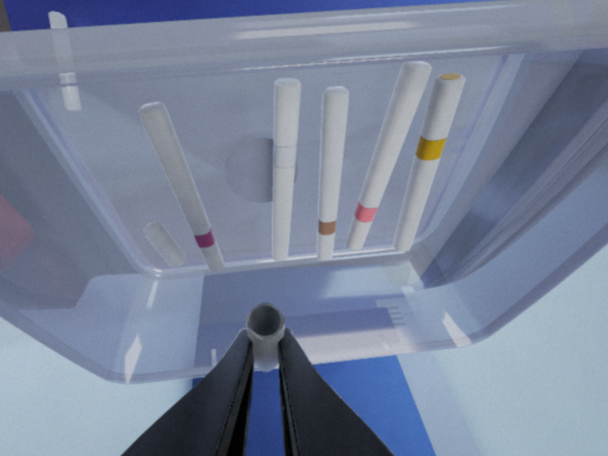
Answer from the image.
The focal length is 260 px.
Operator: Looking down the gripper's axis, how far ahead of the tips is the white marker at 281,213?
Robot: 76 mm.
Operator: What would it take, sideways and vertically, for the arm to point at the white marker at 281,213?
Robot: 8 mm to the right, 33 mm up.
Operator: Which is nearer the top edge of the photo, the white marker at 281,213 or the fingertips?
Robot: The white marker at 281,213.
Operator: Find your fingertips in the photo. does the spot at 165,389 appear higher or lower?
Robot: Lower.
